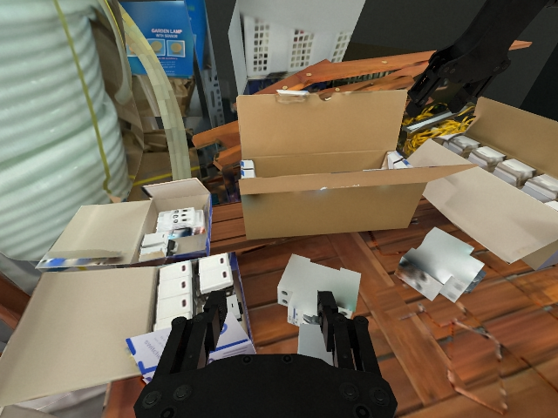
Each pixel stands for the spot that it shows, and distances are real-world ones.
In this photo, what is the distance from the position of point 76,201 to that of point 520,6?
791mm

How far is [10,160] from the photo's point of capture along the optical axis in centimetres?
46.3

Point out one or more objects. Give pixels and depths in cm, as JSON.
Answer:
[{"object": "long open cardboard box", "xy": [330, 185], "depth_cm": 33.4}, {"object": "switch", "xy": [173, 306], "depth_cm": 27.6}, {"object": "circuit breaker", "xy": [447, 252], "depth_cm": 33.5}]

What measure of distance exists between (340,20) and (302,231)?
60.6 cm

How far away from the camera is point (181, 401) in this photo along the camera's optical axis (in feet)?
0.282

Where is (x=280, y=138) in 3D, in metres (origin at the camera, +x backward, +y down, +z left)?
(-0.408, -0.115, -0.002)

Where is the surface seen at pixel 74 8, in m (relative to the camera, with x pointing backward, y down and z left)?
(-0.426, -0.345, 0.351)

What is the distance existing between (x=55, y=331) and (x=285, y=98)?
38.6cm

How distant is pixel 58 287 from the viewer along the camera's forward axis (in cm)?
26.0

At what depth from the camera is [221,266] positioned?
1.045 feet

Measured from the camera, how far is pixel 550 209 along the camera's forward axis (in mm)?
326

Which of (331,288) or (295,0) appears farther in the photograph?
(295,0)

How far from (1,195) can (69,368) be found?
1.679ft

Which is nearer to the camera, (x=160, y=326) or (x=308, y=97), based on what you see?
(x=160, y=326)

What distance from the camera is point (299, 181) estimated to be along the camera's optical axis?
0.948 ft

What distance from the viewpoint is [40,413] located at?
0.488m

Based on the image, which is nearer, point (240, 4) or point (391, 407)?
point (391, 407)

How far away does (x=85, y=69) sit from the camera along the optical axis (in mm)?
475
